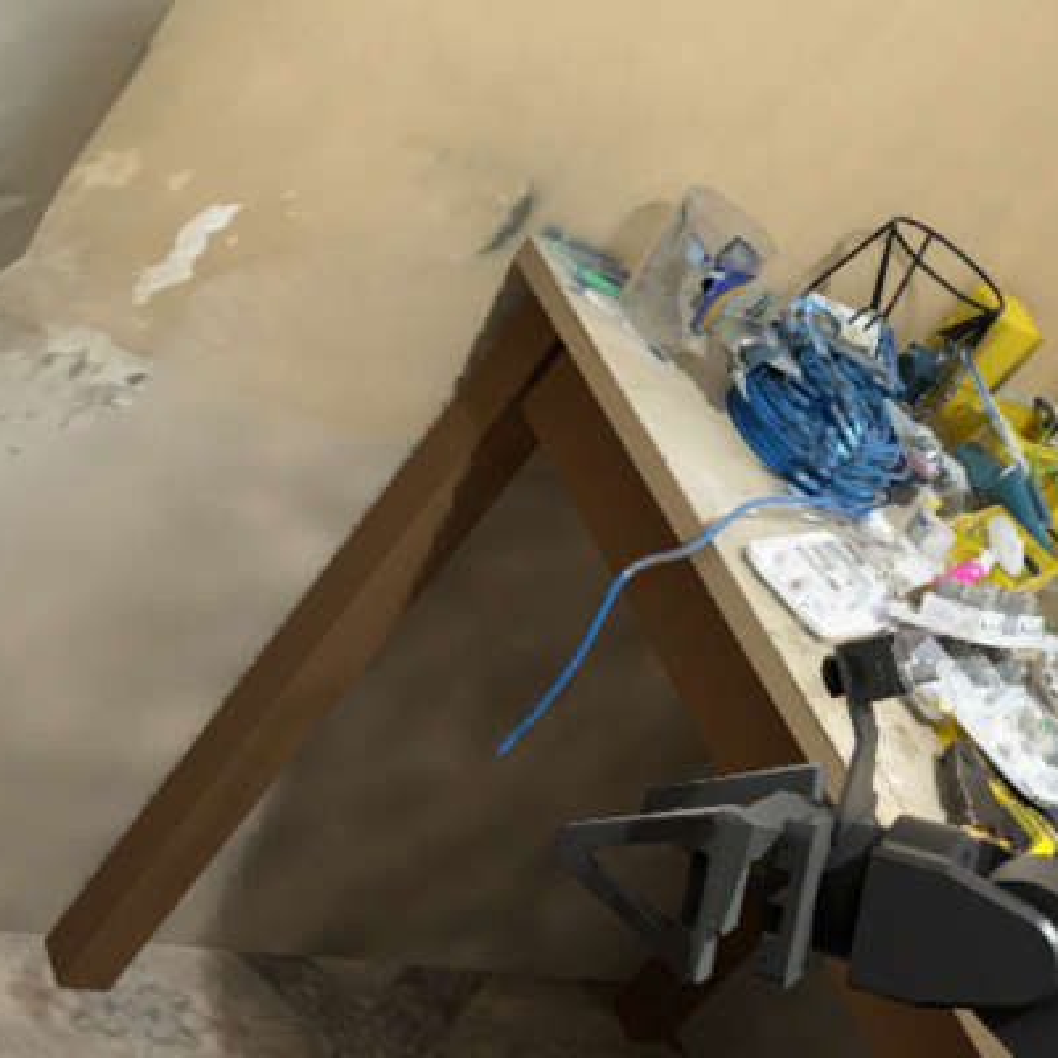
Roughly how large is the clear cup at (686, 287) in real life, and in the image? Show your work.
Real span ≈ 11.5 cm
Endpoints: (650, 343), (740, 209)
Span in pixels = √((740 − 650)² + (343 − 209)²) = 161 px
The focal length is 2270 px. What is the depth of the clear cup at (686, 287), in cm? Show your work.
Depth = focal length × real span / span in pixels = 2270 × 11.5 / 161 = 162.1 cm
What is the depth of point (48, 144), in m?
1.35
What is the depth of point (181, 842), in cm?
179.7
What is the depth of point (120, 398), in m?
1.52
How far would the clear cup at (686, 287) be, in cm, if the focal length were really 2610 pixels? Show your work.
Depth = focal length × real span / span in pixels = 2610 × 11.5 / 161 = 186.4 cm
